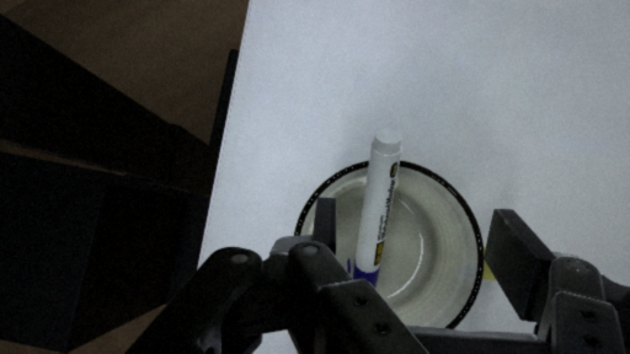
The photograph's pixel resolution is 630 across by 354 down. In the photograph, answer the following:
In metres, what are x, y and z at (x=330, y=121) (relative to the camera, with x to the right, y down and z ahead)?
(0.011, -0.040, 0.322)

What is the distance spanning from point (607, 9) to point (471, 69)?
108mm

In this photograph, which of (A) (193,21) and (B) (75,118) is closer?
(B) (75,118)

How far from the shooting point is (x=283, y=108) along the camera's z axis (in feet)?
1.064

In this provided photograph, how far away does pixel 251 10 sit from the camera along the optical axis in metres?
0.332

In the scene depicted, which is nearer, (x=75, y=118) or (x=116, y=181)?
(x=75, y=118)

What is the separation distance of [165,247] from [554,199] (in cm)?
70.3

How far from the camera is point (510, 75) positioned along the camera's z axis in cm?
32.2

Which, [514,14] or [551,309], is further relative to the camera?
[514,14]

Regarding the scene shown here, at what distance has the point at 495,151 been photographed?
0.317 meters

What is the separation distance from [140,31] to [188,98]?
0.678ft

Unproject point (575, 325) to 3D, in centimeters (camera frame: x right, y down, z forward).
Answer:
(5.2, 3.0, 9.0)

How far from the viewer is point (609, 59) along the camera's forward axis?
0.322m

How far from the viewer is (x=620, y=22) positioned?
324 mm

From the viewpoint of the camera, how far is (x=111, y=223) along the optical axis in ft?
2.001

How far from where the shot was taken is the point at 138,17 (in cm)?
108.9

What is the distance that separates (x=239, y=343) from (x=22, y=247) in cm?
57.8
